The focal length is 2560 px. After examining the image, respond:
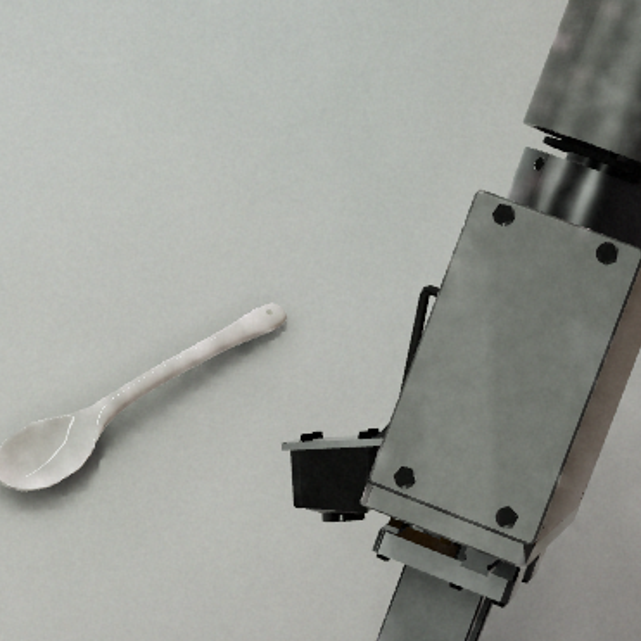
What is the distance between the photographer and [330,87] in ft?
3.132

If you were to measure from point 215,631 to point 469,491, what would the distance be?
0.172m

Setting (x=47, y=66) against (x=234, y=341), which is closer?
(x=234, y=341)

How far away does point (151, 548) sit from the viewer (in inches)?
31.08

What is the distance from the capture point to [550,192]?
0.674 meters

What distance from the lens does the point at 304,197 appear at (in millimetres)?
910

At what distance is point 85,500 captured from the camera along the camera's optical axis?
0.799 metres

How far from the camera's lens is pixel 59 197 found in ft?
2.929

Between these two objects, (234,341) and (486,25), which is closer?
(234,341)

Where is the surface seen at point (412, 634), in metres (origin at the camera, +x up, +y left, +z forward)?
(-0.083, -0.024, 0.678)

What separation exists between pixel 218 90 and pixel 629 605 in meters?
0.262

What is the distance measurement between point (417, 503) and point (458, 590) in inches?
1.87

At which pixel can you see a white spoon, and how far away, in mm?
(33, 448), 806 mm

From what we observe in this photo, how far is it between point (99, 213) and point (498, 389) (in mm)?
300

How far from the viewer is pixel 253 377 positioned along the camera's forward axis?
846 millimetres

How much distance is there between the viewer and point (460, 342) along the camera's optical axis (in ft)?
2.041

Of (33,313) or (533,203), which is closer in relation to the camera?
(533,203)

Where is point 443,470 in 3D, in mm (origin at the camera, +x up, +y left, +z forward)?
(-37, -30, 623)
